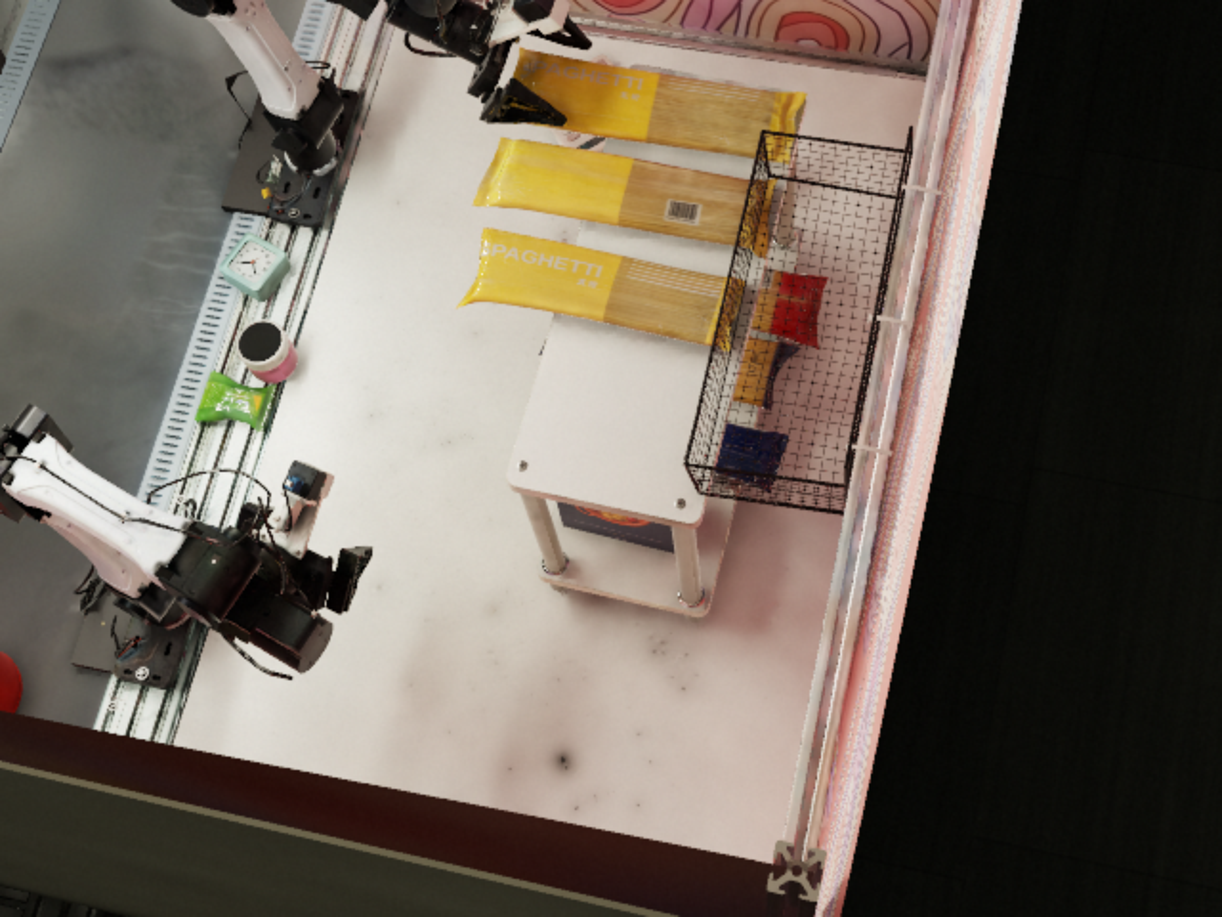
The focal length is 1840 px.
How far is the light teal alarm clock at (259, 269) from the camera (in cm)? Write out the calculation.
Physical size ≈ 7.2 cm
Opposite edges: (233, 248), (278, 285)
Size in the image = √((278 - 233)² + (285 - 248)²) = 58 px
Distance = focal length × physical size / size in the image = 1840 × 7.2 / 58 = 228.4 cm
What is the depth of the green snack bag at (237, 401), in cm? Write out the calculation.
Physical size ≈ 8.3 cm
Opposite edges: (202, 394), (268, 409)
Size in the image = √((268 - 202)² + (409 - 394)²) = 68 px
Distance = focal length × physical size / size in the image = 1840 × 8.3 / 68 = 224.6 cm
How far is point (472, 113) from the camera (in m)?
2.38
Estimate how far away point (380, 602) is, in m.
2.13
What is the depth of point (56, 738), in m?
1.22
